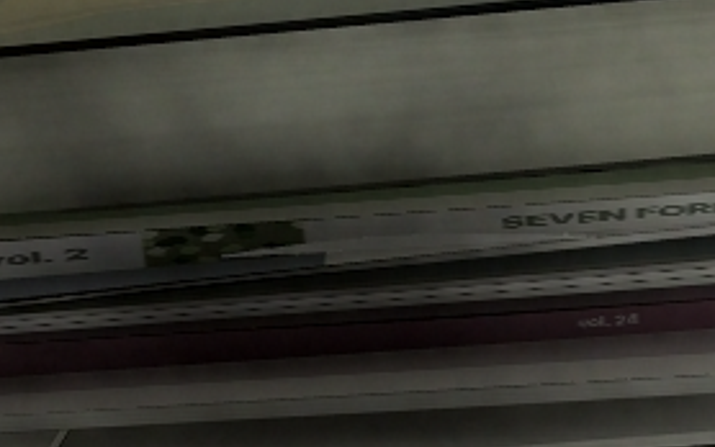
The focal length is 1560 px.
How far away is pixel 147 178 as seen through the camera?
0.346 metres

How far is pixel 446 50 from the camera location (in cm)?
33.2

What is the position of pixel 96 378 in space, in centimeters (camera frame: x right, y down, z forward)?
(-5.3, 3.1, 31.8)

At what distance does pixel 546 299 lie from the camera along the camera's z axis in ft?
1.020

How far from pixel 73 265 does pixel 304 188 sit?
0.052 metres

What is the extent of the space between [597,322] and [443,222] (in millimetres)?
39

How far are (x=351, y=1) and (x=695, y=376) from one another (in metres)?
0.114

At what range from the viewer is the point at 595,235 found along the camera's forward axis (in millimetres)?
318

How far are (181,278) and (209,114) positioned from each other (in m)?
0.039

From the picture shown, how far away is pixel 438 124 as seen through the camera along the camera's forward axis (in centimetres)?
33.8

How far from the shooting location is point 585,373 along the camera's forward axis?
0.293 metres

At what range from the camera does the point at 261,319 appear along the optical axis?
1.041 feet

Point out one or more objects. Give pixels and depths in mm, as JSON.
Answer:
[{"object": "purple magazine", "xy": [667, 312], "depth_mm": 304}, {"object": "thin magazine", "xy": [397, 255], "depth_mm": 320}]

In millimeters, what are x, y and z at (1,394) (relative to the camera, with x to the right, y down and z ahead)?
(-71, 34, 317)

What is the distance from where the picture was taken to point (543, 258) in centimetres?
31.7
